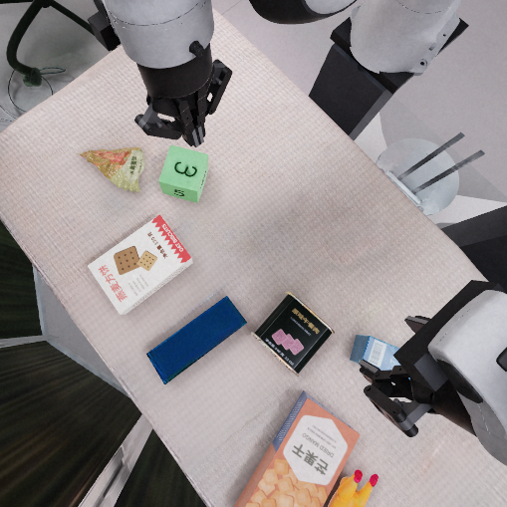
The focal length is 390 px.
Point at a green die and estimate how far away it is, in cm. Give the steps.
Location: (182, 184)
Endpoints: (177, 197), (191, 149)
Span in pixels = √((191 − 177)² + (197 − 149)²) = 50 px
Actual span ≈ 9.2 cm
Depth = focal length × actual span ÷ span in pixels = 390 × 9.2 ÷ 50 = 71.8 cm
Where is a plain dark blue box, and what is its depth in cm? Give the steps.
Location: (213, 334)
Endpoints: (155, 369), (237, 308)
Span in pixels = √((237 − 155)² + (369 − 308)²) = 102 px
Actual span ≈ 16.1 cm
Depth = focal length × actual span ÷ span in pixels = 390 × 16.1 ÷ 102 = 61.6 cm
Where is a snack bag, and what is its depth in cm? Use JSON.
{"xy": [109, 162], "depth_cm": 69.9}
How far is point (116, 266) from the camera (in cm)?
64.4
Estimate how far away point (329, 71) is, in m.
0.84
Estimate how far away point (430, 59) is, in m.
0.74
